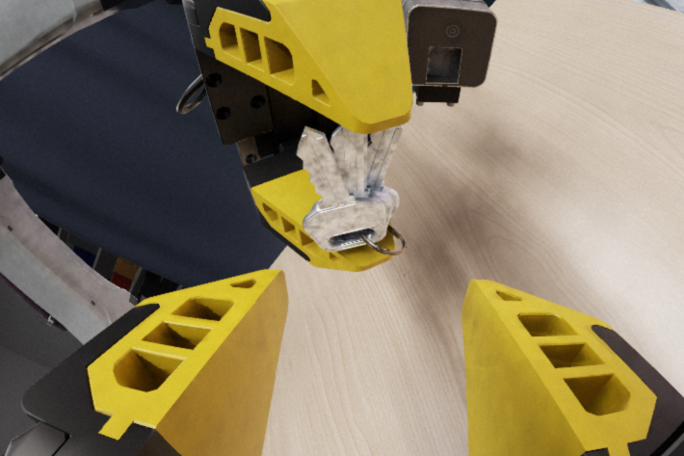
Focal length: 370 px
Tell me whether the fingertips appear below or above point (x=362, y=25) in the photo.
The fingertips appear below point (x=362, y=25) in the photo.

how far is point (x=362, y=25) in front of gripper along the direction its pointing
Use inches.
0.7 in more.

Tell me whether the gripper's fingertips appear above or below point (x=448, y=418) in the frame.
The gripper's fingertips appear above point (x=448, y=418) in the frame.

